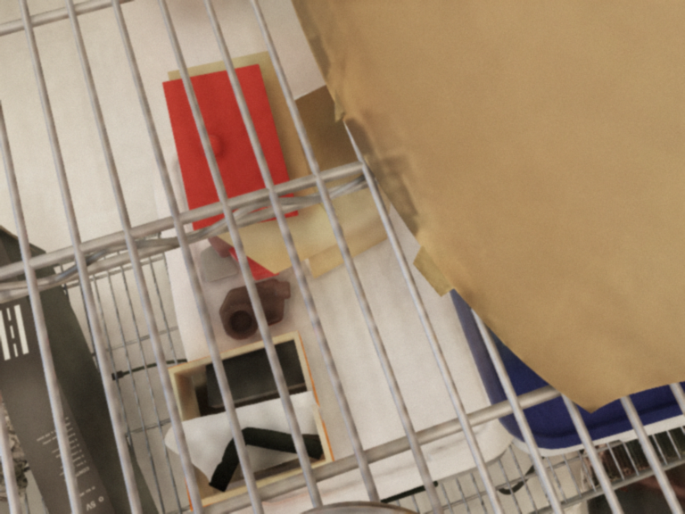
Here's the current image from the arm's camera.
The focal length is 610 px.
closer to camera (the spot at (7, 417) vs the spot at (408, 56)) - the spot at (408, 56)
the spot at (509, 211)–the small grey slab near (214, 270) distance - 505 mm
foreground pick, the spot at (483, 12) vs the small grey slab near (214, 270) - the spot at (483, 12)
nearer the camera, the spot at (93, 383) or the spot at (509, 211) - the spot at (509, 211)
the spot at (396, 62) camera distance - 236 mm
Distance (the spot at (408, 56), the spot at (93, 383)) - 679 mm
